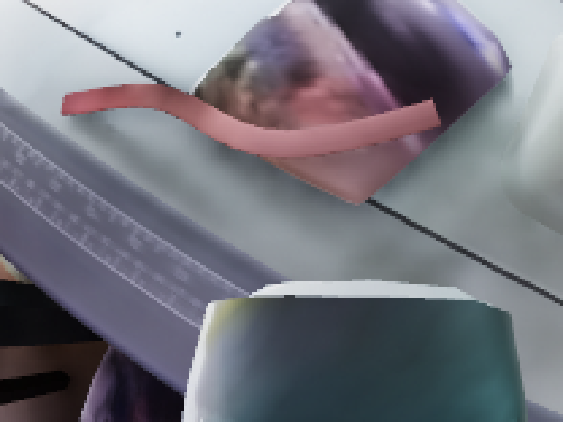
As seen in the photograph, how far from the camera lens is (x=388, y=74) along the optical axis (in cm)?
22.0

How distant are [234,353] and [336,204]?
0.157 m

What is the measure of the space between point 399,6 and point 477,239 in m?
0.111

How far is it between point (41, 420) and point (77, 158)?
36.01 inches

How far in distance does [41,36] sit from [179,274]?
0.488 ft

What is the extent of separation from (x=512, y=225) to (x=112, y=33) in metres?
0.217

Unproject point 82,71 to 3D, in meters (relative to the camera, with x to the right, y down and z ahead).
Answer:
(-0.102, -0.067, 0.252)

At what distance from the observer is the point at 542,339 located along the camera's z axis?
214 millimetres

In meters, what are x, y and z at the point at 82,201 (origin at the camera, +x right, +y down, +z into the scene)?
(-0.093, -0.002, 0.240)

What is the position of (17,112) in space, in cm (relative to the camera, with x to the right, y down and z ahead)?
(-13.7, -4.6, 25.1)

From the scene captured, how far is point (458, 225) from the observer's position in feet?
0.742

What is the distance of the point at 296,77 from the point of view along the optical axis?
223 mm

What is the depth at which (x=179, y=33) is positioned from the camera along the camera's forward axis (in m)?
0.252

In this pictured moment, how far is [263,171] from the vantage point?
0.237 m

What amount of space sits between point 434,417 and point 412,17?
19.2 cm

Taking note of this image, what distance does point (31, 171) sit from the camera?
0.801ft

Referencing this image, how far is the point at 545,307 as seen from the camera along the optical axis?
21.7 centimetres

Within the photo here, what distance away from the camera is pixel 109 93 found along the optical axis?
240 mm
